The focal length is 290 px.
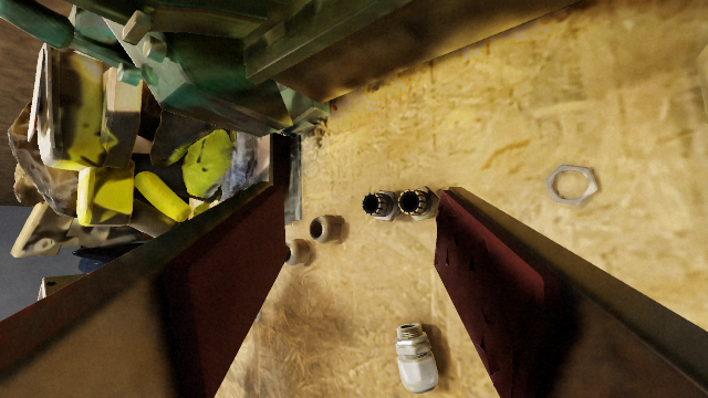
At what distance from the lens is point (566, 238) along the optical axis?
0.191 metres

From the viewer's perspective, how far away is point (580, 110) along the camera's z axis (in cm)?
19.3

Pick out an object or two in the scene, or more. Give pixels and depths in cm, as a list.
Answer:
- cap [328, 223]: 29.1 cm
- gland [410, 360]: 21.8 cm
- lock nut [575, 168]: 18.8 cm

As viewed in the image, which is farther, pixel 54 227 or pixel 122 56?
pixel 54 227

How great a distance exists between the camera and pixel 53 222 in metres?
0.502

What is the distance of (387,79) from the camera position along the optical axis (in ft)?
0.944

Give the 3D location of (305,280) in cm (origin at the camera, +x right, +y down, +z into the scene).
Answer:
(-5.6, 9.4, 33.1)

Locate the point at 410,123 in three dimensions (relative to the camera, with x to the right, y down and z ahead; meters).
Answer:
(0.053, -0.071, 0.268)

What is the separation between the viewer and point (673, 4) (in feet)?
0.559

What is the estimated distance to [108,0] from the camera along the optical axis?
12.7cm

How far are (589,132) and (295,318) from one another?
326mm

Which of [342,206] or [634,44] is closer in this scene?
[634,44]

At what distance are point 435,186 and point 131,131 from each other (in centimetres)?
33.0

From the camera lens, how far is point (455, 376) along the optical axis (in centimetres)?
22.5

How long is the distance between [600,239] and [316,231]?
235 mm

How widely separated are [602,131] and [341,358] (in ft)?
0.956

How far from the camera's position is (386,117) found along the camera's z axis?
11.20 inches

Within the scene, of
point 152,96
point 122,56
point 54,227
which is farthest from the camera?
point 152,96
